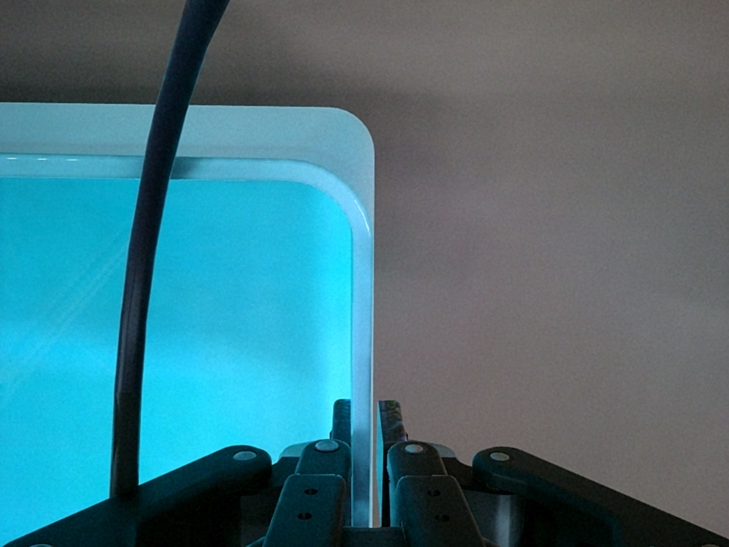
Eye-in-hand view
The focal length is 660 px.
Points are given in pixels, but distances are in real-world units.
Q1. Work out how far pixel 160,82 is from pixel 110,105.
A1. 10.1 centimetres

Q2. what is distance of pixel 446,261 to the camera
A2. 31.8 centimetres

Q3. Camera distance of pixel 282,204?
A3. 22.9 centimetres

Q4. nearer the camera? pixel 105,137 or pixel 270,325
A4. Pixel 105,137

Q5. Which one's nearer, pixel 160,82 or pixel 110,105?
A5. Pixel 110,105

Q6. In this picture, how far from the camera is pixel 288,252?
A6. 23.6 centimetres

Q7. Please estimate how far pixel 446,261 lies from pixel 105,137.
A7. 19.8 centimetres

